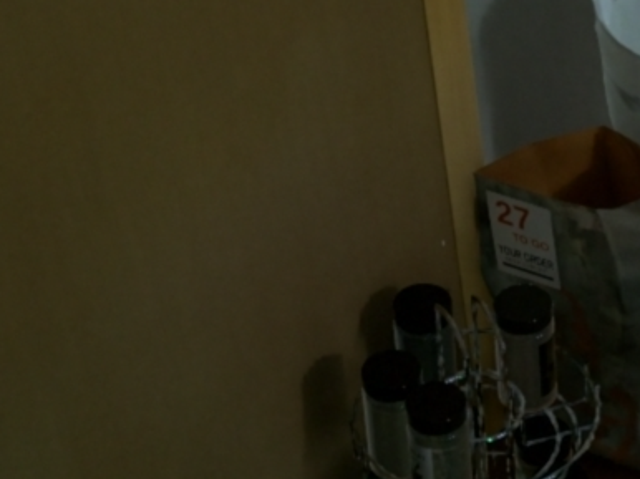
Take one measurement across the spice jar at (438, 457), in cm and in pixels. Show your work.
Physical size ≈ 4.2 cm
Endpoints: (409, 459), (470, 455)
Apparent size = √((470 - 409)² + (459 - 455)²) = 61 px
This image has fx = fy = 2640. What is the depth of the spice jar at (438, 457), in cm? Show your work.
Depth = focal length · physical size / apparent size = 2640 · 4.2 / 61 = 181.8 cm
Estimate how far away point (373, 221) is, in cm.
190.5
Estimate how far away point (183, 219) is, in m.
1.75
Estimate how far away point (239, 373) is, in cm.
184.9
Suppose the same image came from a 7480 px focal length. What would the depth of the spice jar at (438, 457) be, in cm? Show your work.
Depth = focal length · physical size / apparent size = 7480 · 4.2 / 61 = 515.0 cm
